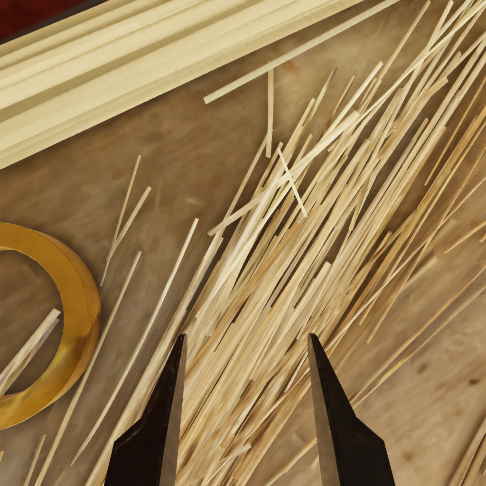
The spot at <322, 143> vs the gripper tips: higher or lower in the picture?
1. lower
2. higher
2.

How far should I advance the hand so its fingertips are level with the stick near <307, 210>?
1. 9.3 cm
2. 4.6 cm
1.

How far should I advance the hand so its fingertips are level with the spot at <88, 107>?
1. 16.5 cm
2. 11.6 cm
2.

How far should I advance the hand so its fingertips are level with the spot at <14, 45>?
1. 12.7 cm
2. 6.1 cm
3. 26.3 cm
1.

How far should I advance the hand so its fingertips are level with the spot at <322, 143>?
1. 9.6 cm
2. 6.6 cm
1.

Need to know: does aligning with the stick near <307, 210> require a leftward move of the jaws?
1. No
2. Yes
1.

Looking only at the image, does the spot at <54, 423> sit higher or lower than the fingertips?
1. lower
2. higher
1.

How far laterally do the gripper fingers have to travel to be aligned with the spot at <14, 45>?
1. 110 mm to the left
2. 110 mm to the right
1.

